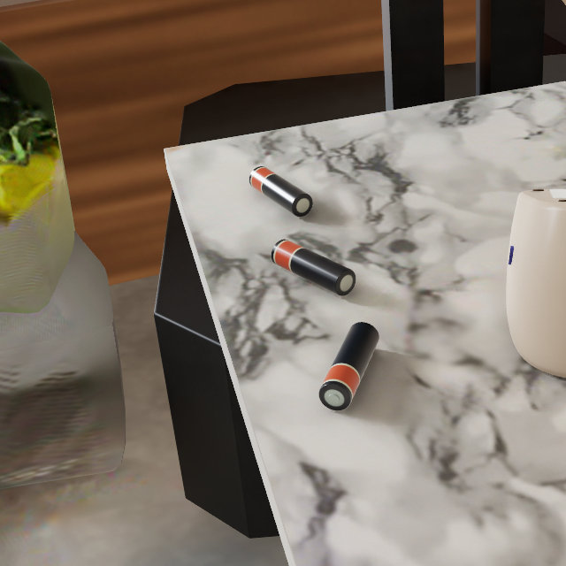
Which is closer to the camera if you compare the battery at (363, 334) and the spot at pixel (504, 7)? battery at (363, 334)
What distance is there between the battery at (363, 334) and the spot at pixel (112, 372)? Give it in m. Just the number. 0.646
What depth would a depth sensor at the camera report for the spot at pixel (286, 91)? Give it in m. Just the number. 1.375
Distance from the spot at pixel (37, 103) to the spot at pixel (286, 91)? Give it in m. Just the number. 0.372
